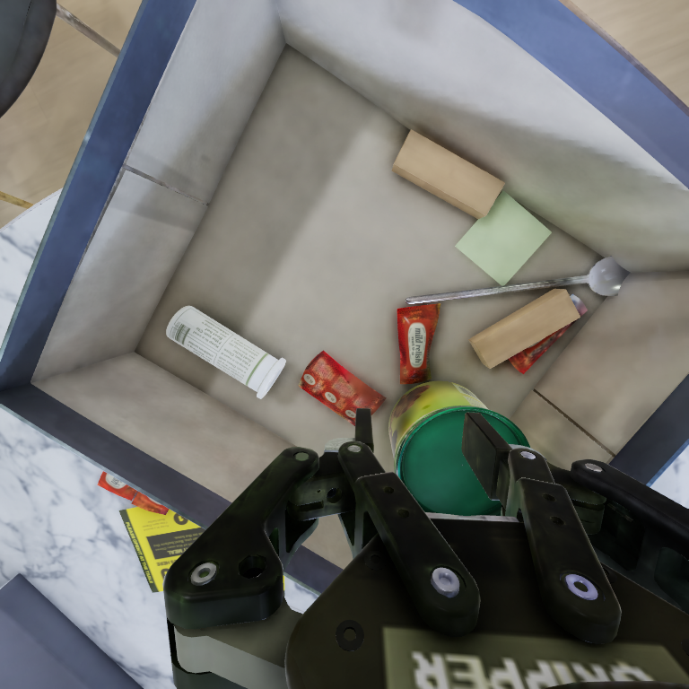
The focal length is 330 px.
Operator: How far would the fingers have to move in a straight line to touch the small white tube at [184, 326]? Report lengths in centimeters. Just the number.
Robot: 18.3
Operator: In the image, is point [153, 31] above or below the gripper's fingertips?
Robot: above
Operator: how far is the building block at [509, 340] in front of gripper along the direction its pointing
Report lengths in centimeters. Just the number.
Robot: 9.7
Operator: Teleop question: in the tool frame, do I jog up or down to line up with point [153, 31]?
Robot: up
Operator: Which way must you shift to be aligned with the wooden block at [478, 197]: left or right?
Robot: right
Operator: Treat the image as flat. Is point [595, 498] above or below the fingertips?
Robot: below
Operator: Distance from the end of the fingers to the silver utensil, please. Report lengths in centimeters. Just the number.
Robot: 20.4
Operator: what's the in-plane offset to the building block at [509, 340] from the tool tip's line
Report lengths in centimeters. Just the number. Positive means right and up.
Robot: [8.7, 2.5]
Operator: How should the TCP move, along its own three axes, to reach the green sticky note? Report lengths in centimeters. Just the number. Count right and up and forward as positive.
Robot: [8.6, 10.7, 11.1]
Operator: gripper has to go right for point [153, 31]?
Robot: no
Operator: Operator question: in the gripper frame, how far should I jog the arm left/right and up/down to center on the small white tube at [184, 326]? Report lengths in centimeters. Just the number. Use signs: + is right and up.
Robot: [-15.8, 3.6]
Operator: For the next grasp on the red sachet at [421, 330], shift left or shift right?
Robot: right
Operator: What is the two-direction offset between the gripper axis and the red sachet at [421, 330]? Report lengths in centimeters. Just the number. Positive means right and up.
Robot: [2.1, 3.1]
